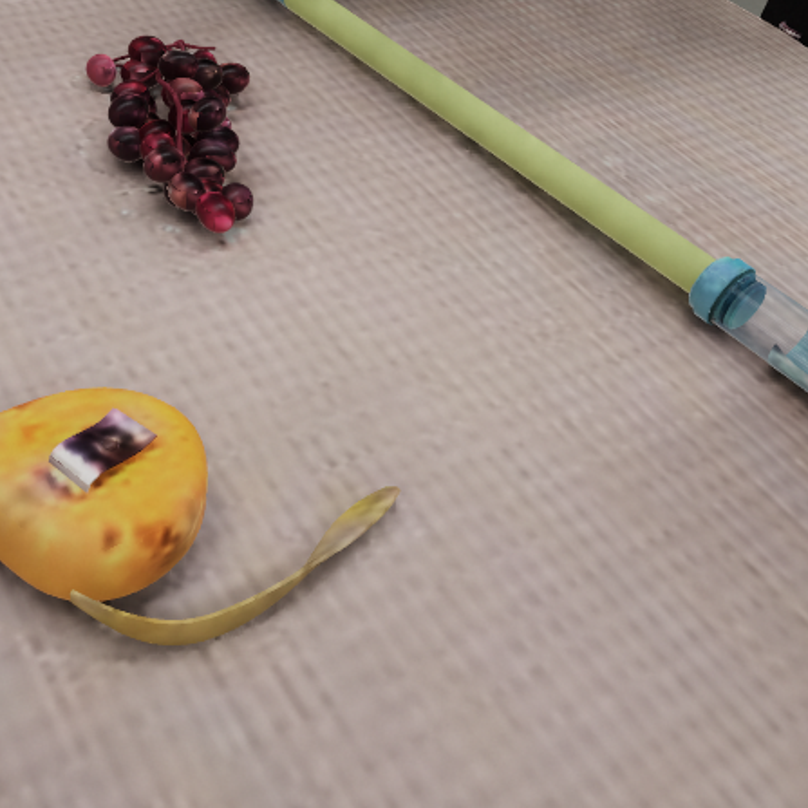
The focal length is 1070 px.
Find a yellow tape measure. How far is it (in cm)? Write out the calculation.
Location: (138, 476)
Edge pixels: (101, 622), (179, 412)
Apparent span = sqrt((179 - 101)**2 + (622 - 412)**2) = 224 px
Actual span ~ 7.5 cm
Distance = focal length * actual span / apparent span = 1070 * 7.5 / 224 = 35.8 cm
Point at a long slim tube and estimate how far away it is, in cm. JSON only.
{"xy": [760, 306], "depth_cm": 45.7}
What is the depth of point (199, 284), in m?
0.465
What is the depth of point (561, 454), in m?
0.417
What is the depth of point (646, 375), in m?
0.457
